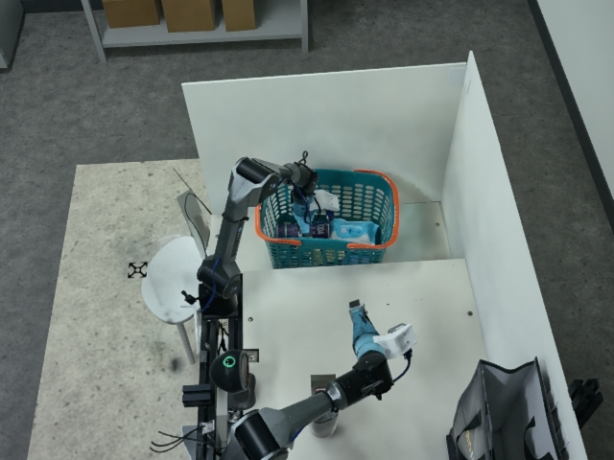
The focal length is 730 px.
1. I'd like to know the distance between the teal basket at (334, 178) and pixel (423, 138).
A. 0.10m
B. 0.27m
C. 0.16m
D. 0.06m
B
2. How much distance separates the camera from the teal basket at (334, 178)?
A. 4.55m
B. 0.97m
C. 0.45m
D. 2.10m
D
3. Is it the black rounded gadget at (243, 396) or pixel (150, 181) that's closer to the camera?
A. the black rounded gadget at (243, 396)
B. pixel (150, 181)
A
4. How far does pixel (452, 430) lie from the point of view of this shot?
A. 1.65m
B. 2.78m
A
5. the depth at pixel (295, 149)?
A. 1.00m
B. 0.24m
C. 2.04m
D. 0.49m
C
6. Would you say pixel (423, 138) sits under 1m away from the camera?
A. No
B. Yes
A
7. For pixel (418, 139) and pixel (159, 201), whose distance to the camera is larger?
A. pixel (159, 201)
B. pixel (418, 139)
A
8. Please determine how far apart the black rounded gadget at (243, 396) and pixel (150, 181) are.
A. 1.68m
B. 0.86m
A
